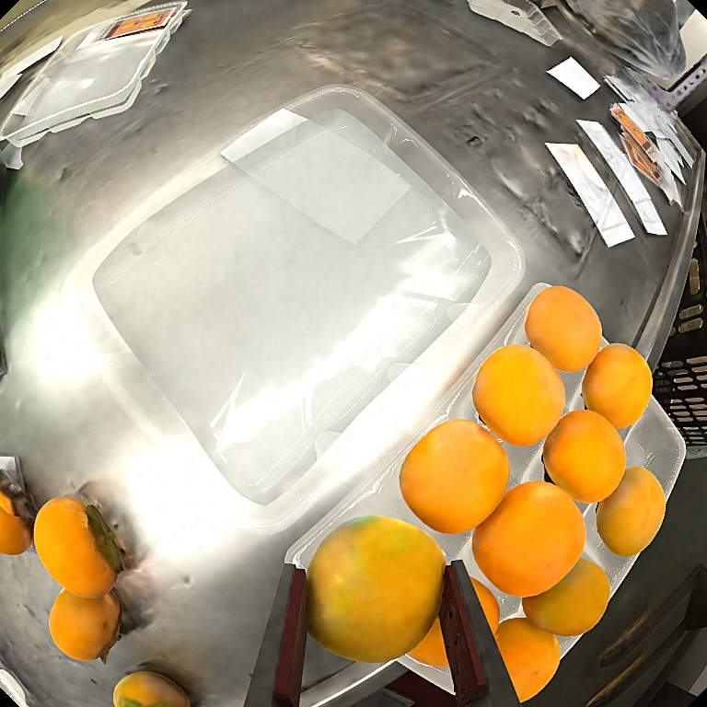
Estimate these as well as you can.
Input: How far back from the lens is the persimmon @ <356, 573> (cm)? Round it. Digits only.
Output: 8
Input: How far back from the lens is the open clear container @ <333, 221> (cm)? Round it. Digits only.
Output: 18
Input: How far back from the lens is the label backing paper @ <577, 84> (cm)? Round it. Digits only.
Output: 29
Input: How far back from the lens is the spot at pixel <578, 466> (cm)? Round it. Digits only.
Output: 13
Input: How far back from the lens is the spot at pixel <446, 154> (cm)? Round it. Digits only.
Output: 21
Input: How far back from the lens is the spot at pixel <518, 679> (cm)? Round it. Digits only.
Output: 9
